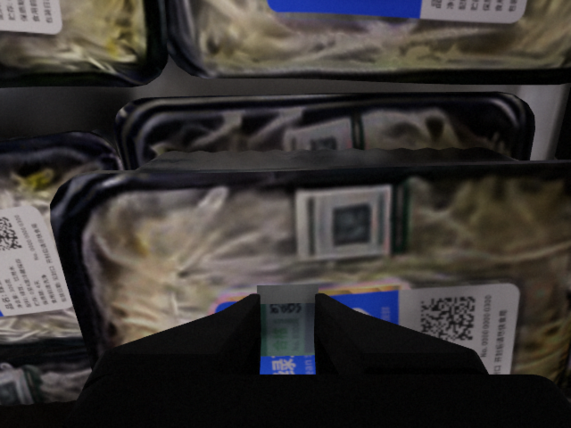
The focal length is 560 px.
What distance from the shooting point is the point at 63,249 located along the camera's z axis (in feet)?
0.603

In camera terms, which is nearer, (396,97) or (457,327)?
(457,327)

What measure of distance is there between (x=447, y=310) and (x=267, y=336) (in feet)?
0.208

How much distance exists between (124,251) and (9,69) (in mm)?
112

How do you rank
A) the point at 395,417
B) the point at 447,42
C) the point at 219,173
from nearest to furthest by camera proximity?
the point at 395,417, the point at 219,173, the point at 447,42

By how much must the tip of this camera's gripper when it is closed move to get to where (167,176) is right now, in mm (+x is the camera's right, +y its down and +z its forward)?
(-37, -41, 9)

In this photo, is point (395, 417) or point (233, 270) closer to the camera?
point (395, 417)

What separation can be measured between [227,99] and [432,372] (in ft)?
0.590

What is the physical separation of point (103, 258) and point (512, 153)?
18.2 cm

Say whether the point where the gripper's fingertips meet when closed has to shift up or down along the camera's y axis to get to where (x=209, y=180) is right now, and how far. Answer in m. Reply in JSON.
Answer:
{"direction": "up", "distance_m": 0.039}

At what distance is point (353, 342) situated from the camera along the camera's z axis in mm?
93

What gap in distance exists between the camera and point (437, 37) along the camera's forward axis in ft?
0.731

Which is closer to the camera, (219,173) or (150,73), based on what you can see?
(219,173)

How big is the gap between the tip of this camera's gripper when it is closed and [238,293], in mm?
25

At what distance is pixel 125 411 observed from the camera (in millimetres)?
76

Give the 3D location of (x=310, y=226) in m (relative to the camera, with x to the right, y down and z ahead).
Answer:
(0.008, 0.004, 0.175)

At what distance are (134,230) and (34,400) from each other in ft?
0.654

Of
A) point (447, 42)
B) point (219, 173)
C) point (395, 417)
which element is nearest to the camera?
point (395, 417)

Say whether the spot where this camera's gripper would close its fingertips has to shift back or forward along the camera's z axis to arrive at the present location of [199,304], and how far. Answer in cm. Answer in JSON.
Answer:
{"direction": "forward", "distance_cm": 2.1}

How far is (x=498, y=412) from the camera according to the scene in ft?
0.244

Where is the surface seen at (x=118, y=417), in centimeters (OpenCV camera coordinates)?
(-2.2, 2.7, 7.5)

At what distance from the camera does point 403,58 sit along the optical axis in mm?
228

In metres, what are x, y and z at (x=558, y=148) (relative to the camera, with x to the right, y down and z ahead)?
(0.433, -0.104, 0.884)

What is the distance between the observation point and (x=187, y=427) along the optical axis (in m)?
0.075

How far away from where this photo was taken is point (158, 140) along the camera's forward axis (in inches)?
9.72

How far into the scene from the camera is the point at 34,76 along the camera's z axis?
23.5cm

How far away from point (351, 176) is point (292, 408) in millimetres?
105
